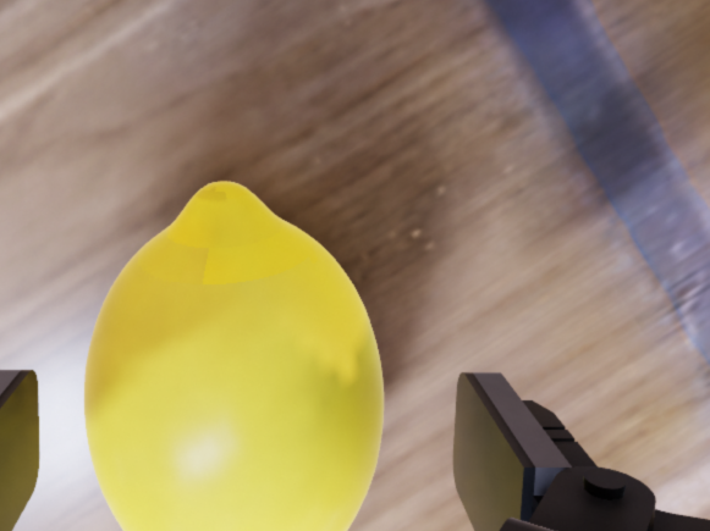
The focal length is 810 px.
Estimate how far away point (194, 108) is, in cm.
18.3
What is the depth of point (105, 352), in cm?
14.3
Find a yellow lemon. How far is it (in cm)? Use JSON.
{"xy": [203, 438], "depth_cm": 13.3}
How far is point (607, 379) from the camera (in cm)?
19.9
